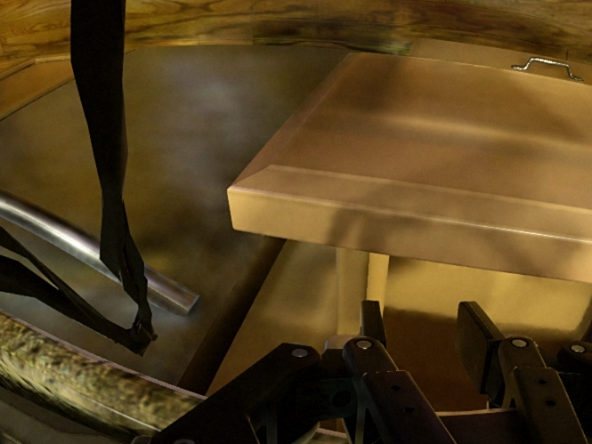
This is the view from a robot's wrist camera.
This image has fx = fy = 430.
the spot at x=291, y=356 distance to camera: 11.2 centimeters
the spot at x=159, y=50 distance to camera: 91.2 centimeters
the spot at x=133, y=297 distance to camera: 8.8 centimeters
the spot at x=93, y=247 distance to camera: 28.1 centimeters
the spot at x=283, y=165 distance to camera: 12.2 centimeters
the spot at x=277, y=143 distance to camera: 13.7 centimeters
